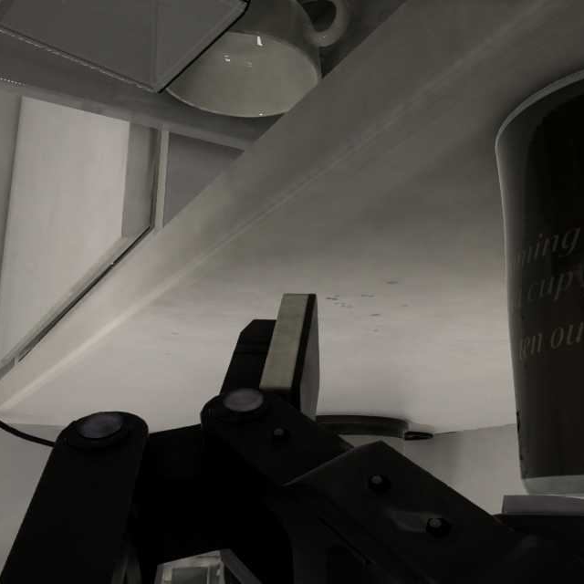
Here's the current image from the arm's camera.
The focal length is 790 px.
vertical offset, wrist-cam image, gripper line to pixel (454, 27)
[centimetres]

5.0 cm up

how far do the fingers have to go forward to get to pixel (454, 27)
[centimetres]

5.9 cm

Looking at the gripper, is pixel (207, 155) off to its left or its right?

Left

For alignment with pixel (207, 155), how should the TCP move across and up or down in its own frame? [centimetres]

14.6 cm left and 6.8 cm down

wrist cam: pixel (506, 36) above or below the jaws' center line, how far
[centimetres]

5.1 cm up

